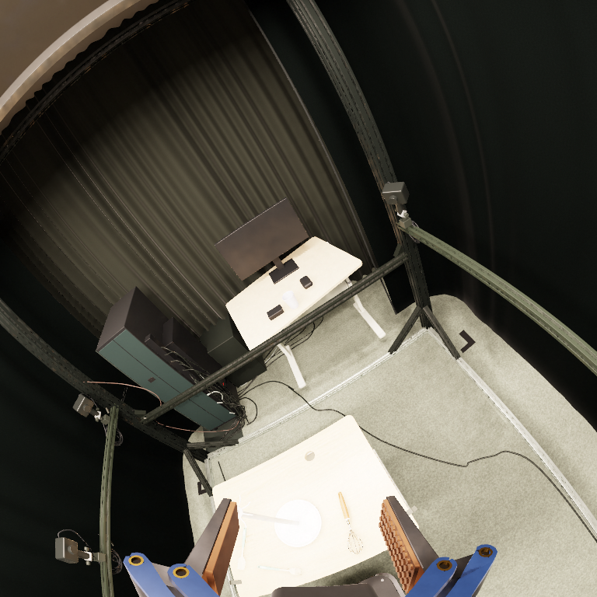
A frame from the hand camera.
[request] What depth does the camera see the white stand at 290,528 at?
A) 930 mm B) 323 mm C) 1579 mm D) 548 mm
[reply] A
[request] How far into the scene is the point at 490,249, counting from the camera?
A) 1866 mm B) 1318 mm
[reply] B
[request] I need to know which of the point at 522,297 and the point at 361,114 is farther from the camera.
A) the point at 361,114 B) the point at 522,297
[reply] A
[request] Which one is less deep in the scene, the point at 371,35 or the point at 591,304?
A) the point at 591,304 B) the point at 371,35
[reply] A
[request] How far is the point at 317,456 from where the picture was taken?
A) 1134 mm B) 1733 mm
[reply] A
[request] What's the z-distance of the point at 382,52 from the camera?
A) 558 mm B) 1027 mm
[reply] B
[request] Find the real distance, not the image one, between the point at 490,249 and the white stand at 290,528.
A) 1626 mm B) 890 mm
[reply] A
